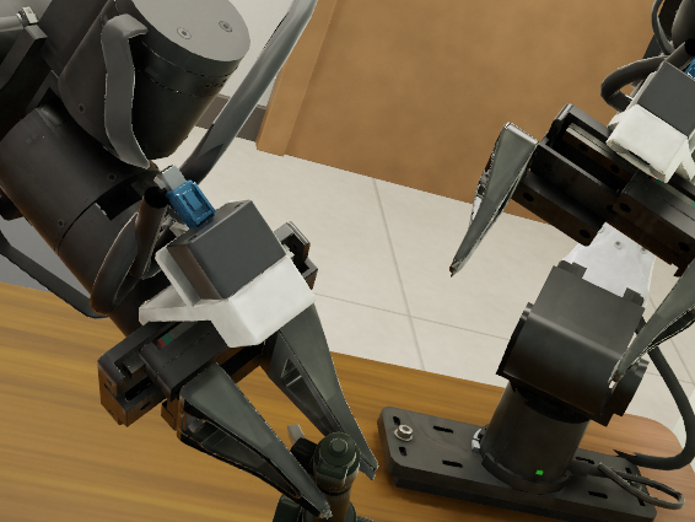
the black mini tripod at pixel (337, 466) distance to camera (centimetres): 62.3
nearer to lens (the point at (615, 199) / the point at (555, 418)): point at (615, 199)
greater camera distance (the point at (172, 280), the point at (496, 436)): point at (496, 436)
